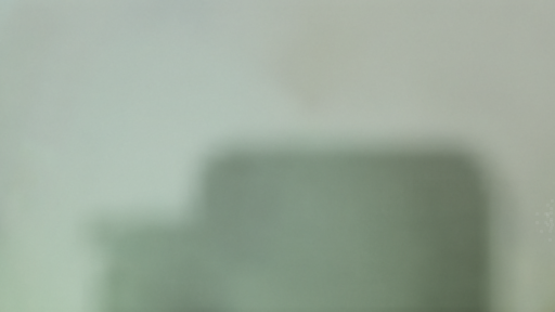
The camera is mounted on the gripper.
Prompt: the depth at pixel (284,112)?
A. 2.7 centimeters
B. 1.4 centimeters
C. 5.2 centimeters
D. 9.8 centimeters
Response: D.

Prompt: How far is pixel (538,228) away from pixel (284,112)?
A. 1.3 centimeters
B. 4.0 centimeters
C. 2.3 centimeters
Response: B.

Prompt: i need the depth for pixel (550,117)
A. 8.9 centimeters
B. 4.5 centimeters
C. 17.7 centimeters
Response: A.

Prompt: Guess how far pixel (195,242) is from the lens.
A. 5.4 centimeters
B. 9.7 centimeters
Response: B.

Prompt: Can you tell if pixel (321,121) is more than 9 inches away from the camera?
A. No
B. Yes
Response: A.

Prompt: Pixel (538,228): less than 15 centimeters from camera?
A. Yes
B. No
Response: A.

